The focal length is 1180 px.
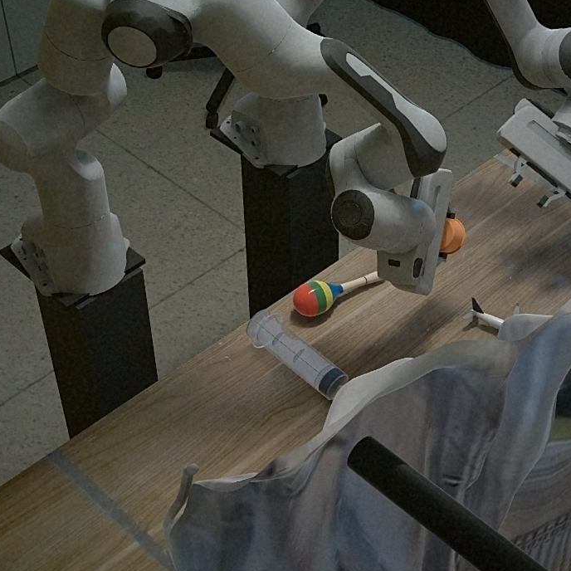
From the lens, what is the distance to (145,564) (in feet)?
5.351

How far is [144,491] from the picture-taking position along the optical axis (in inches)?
67.75

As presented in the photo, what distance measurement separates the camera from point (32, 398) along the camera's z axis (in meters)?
3.004

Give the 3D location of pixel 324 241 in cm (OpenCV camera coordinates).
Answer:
(8.0, -9.1, 244.7)

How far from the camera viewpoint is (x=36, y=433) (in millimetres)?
2921

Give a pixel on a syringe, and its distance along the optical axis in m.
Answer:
(300, 361), 1.840 m

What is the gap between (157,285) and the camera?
3298 millimetres

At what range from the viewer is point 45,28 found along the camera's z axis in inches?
65.17

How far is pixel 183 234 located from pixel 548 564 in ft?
7.774

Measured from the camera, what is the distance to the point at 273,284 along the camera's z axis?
8.187ft

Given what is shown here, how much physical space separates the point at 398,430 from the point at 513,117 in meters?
1.200

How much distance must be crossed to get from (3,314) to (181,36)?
185.3cm

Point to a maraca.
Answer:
[310,298]

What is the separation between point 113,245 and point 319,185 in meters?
0.498

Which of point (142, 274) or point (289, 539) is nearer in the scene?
point (289, 539)

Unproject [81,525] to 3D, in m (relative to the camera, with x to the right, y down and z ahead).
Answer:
(-0.291, 0.343, 1.680)

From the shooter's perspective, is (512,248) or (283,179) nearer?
(512,248)

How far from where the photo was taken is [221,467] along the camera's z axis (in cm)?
175.0

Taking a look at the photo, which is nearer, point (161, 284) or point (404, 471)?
point (404, 471)
